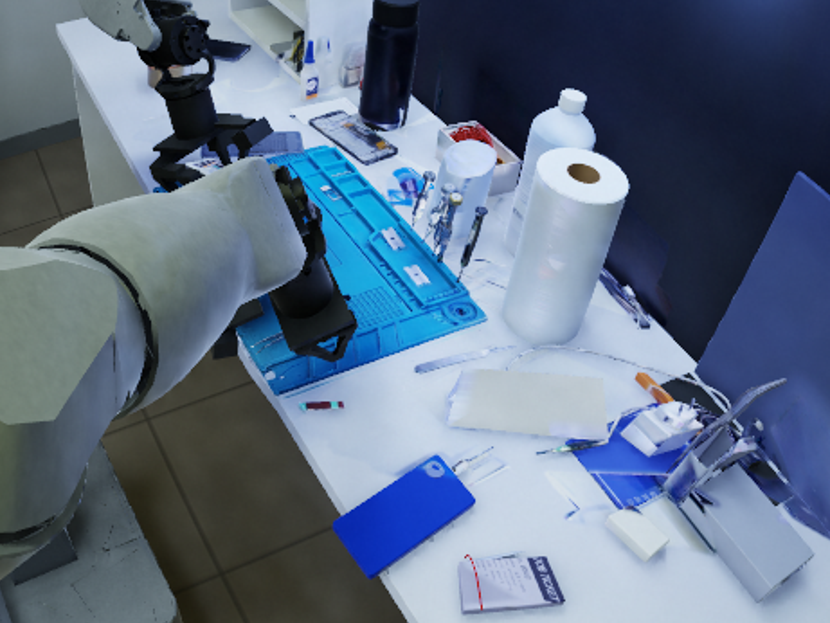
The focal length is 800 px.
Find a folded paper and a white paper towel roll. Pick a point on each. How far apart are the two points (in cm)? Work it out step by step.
Folded paper: at (557, 397), depth ≈ 88.0 cm
White paper towel roll: at (542, 314), depth ≈ 95.8 cm
Difference across the image ≈ 10.2 cm
Depth difference = 95.8 − 88.0 = 7.8 cm
Total distance = √(difference across the image² + depth difference²) = √(10.2² + 7.8²) = 12.8 cm
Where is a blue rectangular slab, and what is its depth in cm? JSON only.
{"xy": [409, 524], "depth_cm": 80.0}
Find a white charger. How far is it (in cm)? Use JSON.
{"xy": [672, 424], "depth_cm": 85.9}
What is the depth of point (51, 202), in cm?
228.3
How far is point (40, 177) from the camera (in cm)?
236.7
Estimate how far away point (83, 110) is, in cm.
169.8
